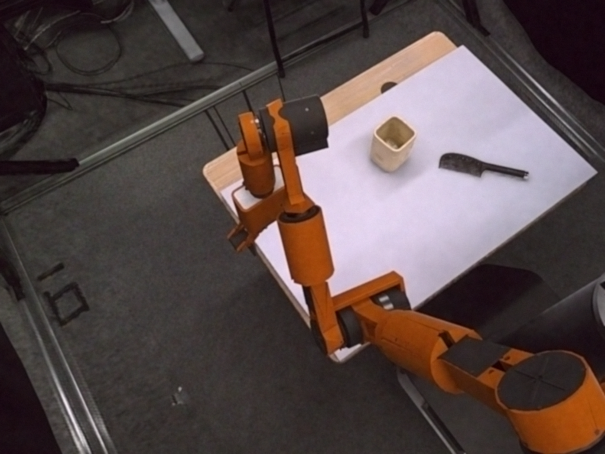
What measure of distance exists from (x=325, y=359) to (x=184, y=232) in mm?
687

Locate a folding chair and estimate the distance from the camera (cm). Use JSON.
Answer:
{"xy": [280, 65], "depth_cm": 218.5}

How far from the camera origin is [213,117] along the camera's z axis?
2.17 m

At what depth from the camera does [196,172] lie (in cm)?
207.3

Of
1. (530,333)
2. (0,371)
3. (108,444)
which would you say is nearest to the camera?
(530,333)

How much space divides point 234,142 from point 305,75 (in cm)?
42.6

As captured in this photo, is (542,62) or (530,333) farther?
(542,62)

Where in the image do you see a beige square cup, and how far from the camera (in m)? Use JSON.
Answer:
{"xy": [387, 142], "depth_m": 1.375}

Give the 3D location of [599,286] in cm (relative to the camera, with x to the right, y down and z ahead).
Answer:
(46.2, 9.2, 83.8)

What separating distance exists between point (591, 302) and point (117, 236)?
5.240ft

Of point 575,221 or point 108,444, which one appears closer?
point 108,444

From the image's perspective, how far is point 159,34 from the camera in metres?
2.34

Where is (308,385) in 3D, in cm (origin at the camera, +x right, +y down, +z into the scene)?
(1.8, 51.7, 176.1)

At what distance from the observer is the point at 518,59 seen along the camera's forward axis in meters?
2.27

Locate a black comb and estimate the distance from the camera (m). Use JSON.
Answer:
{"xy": [526, 173], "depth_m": 1.320}

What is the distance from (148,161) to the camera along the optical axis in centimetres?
209.6

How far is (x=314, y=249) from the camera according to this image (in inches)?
26.56

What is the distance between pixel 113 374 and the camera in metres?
1.78

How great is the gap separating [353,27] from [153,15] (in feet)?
2.91

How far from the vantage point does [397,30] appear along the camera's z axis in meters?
2.34
